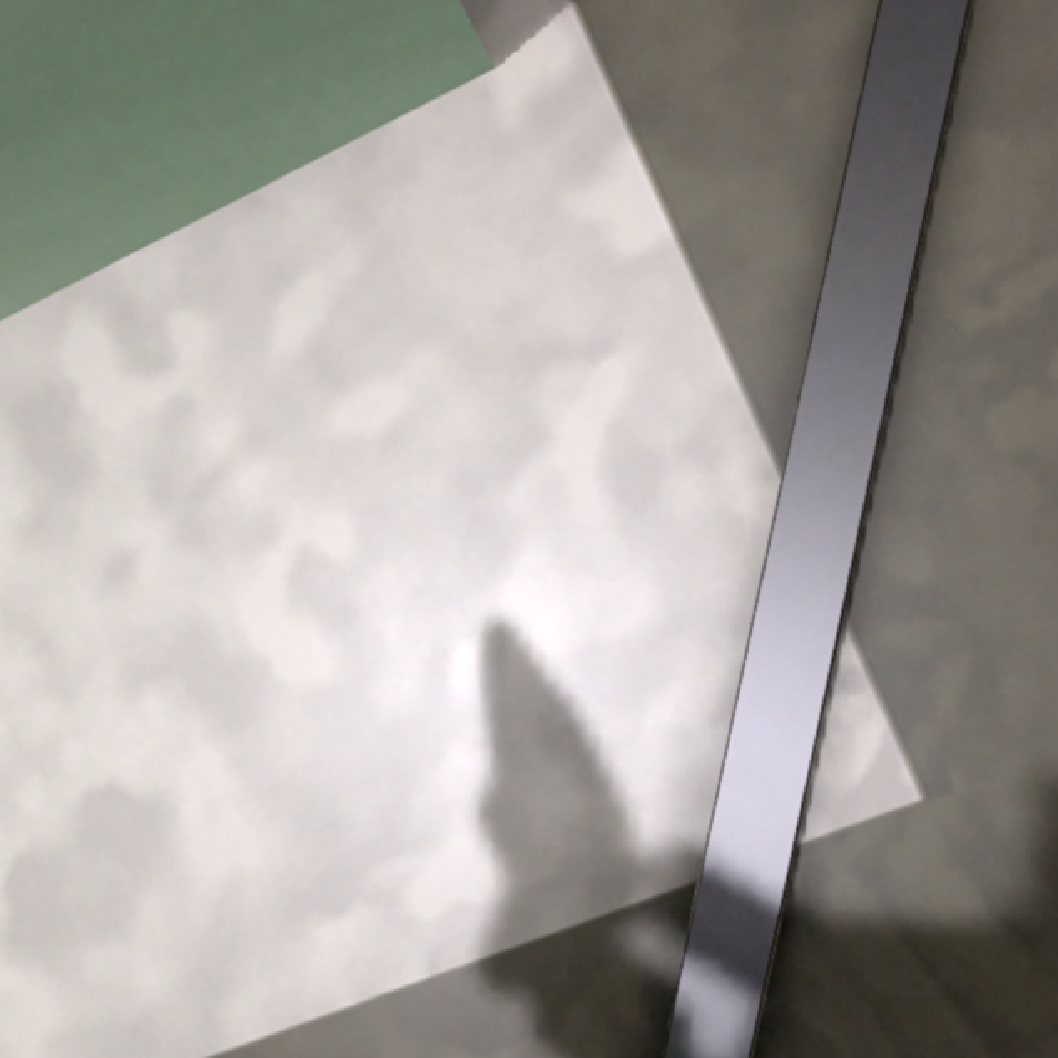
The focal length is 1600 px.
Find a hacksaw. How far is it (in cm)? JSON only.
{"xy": [814, 539], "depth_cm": 25.1}
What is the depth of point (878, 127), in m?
0.25
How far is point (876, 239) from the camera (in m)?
0.25
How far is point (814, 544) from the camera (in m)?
0.25
